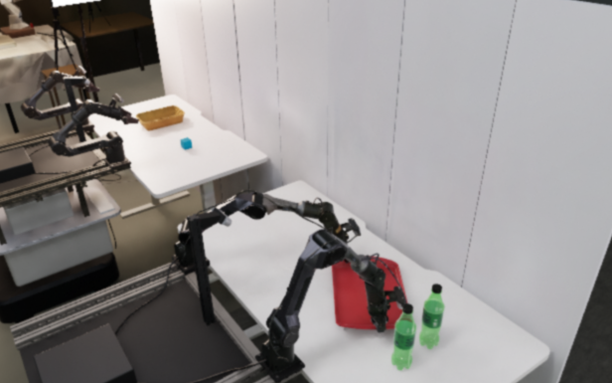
The straight-line distance between the spot at x=270, y=219 and the green bottle at x=402, y=342 is 0.97 m.
From the viewpoint, the basket at x=164, y=119 is farther than the green bottle at x=402, y=342 by approximately 1.65 m.
Looking through the camera, the spot at x=538, y=52 is about 1.44 m away.
Seen from the camera, the spot at x=266, y=67 lies further off than the spot at x=490, y=255 by about 0.81 m.
Going straight from the basket at x=164, y=119 to the spot at x=490, y=255 covers 2.16 m.
In the depth comparison of the spot at x=312, y=129 and the spot at x=431, y=242, the closer one is the spot at x=431, y=242.
